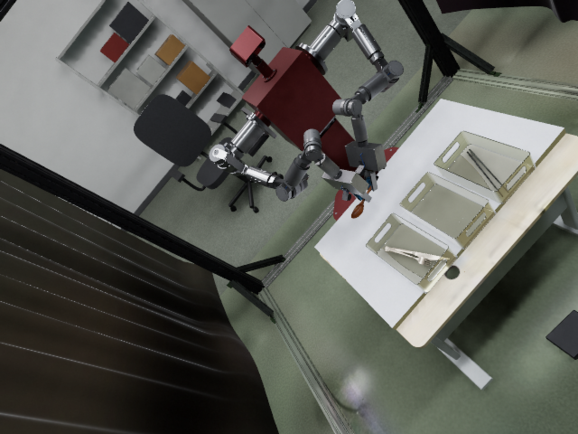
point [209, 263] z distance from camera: 2.36 m
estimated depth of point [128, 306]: 1.97 m
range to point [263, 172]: 1.49 m
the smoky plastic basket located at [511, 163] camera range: 1.22 m
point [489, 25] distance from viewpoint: 2.56 m
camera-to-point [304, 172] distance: 1.29 m
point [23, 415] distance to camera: 1.20 m
